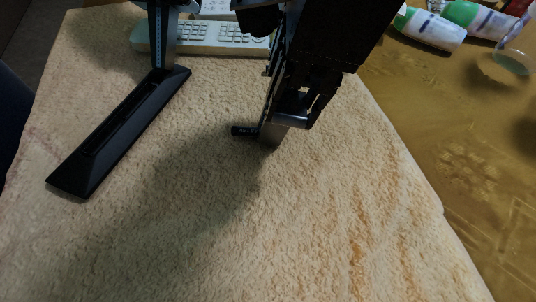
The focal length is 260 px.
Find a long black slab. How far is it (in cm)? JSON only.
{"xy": [157, 82], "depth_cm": 29.3}
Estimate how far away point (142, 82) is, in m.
0.285
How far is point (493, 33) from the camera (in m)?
0.358
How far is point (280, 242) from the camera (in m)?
0.214
